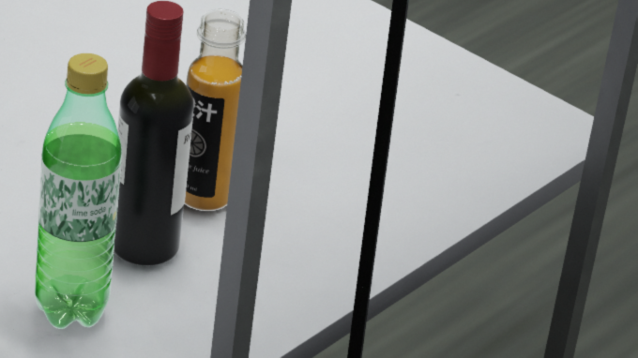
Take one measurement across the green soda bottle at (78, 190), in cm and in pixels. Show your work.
Real span ≈ 6.1 cm
Opposite edges: (40, 189), (118, 193)
Span in pixels = √((118 − 40)² + (193 − 189)²) = 78 px
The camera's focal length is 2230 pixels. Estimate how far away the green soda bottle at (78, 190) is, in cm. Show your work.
Distance from the camera = focal length × real span ÷ span in pixels = 2230 × 6.1 ÷ 78 = 174.4 cm
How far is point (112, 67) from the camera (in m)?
2.13
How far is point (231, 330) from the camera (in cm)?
162.7
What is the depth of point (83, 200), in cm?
171.2
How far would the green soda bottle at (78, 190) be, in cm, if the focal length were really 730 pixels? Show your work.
Distance from the camera = focal length × real span ÷ span in pixels = 730 × 6.1 ÷ 78 = 57.1 cm
